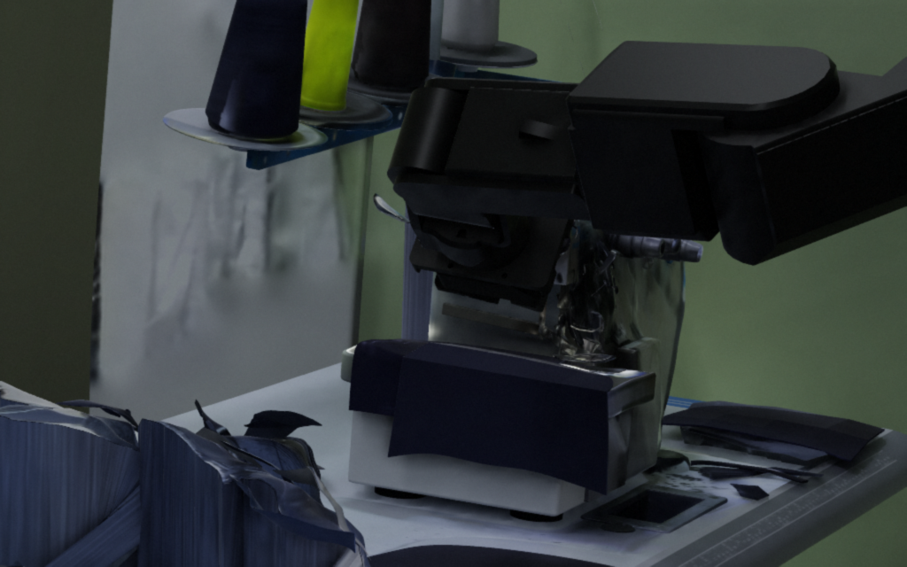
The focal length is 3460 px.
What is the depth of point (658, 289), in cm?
278.9
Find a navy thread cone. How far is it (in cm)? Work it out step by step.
Location: (248, 96)
Endpoints: (218, 64), (302, 71)
Size in pixels = sqrt((302 - 218)^2 + (71 - 64)^2) = 84 px
Real size: about 6.7 cm
Depth = focal length * real size / size in pixels = 3460 * 6.7 / 84 = 276.0 cm
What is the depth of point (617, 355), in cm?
267.5
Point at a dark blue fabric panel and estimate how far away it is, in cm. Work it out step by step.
Location: (488, 415)
Endpoints: (497, 465), (517, 355)
Size in pixels = sqrt((517 - 497)^2 + (465 - 355)^2) = 112 px
Real size: about 8.6 cm
Depth = focal length * real size / size in pixels = 3460 * 8.6 / 112 = 265.7 cm
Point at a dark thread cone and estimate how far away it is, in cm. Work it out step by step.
Location: (406, 63)
Endpoints: (355, 41), (429, 44)
Size in pixels = sqrt((429 - 355)^2 + (44 - 41)^2) = 74 px
Real size: about 6.4 cm
Depth = focal length * real size / size in pixels = 3460 * 6.4 / 74 = 299.2 cm
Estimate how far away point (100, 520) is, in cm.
232.3
